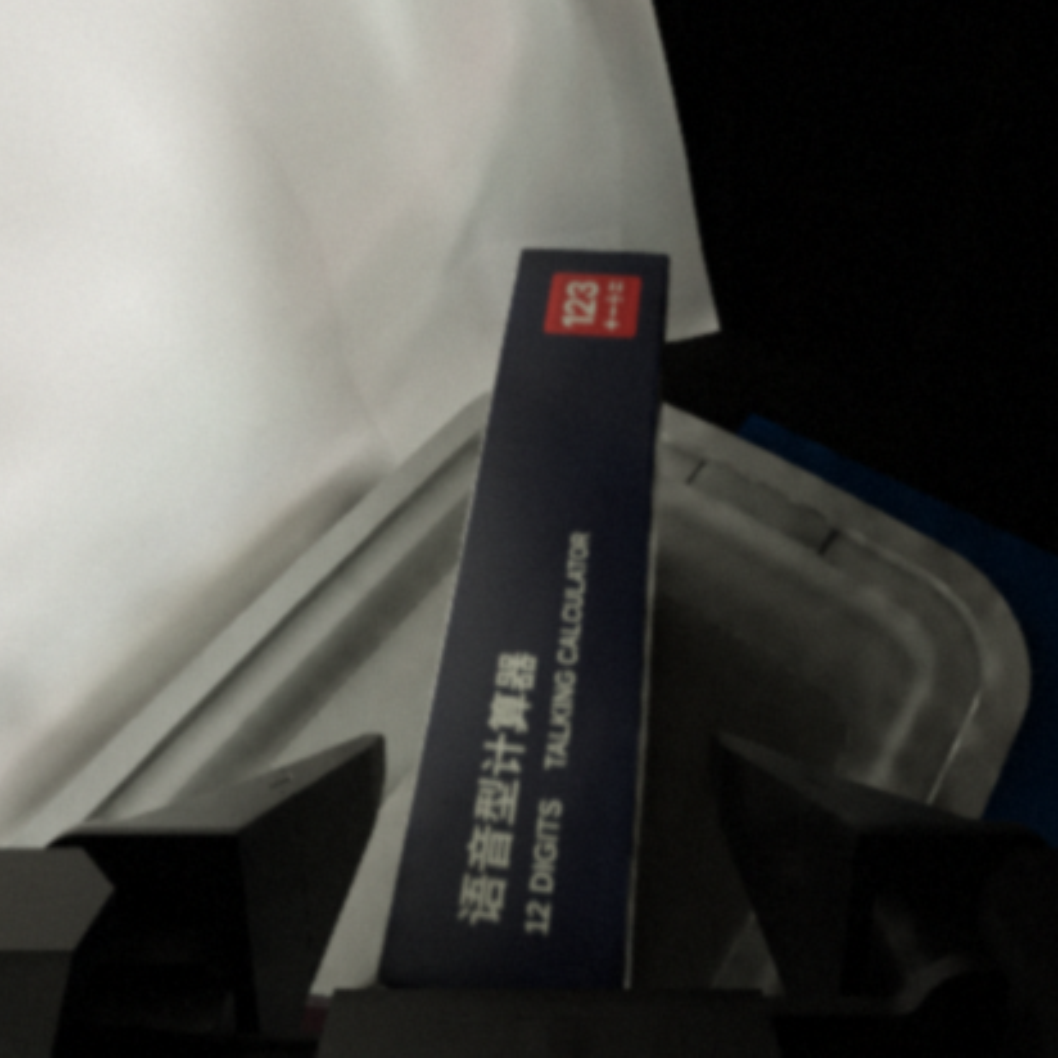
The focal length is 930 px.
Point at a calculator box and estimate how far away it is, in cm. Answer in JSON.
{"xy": [468, 884], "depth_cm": 15.2}
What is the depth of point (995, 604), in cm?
30.9
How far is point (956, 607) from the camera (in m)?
0.314
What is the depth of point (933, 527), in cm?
35.0
